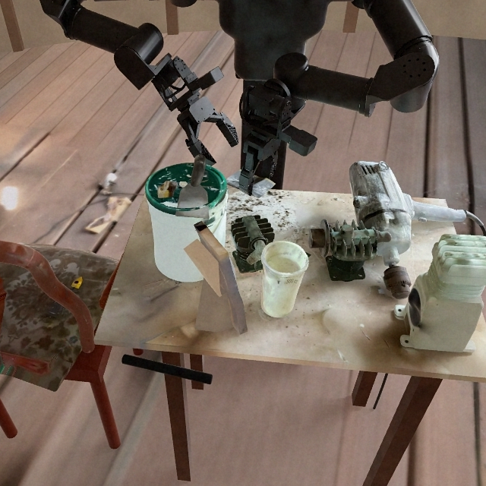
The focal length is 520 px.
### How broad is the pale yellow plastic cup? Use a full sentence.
For the pale yellow plastic cup, the width is 8.3 cm.

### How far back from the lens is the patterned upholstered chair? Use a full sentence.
As far as I can tell, the patterned upholstered chair is 156.5 cm from the camera.

